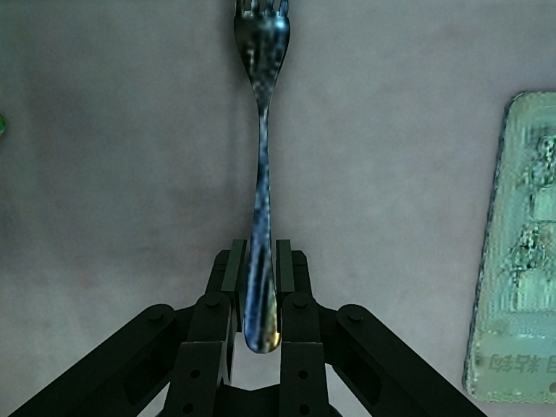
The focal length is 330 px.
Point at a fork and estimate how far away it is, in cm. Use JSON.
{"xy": [258, 52], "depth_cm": 13.9}
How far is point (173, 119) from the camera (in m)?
0.16
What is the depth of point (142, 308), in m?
0.18
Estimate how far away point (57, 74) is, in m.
0.15
